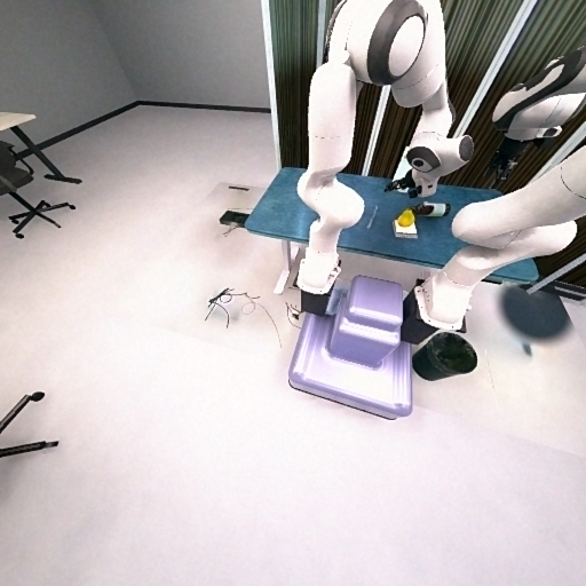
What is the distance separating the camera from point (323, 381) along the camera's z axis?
100.2 cm

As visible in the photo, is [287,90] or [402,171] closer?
[402,171]

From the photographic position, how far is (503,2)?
3.021ft

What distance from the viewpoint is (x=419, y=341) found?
1.030 meters

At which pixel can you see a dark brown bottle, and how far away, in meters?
[429,207], 1.078 meters

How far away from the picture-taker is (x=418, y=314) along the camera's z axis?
784 millimetres

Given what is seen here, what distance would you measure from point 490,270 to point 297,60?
1.607m

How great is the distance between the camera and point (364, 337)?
2.662 feet

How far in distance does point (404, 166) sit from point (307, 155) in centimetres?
96.5

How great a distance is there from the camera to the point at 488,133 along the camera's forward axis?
47.56 inches

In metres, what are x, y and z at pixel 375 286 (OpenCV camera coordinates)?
(0.342, -0.026, 0.840)

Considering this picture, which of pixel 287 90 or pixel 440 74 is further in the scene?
pixel 287 90

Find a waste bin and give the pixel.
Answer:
[446,359]

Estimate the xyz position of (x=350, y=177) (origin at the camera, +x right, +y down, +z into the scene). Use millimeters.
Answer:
(390, -776, 1378)

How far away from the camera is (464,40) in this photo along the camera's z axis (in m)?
1.033

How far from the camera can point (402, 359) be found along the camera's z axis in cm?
103.0

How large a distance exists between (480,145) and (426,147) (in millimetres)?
1074

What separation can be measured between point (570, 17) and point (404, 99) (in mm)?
1175

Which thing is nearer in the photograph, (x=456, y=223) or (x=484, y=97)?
(x=456, y=223)
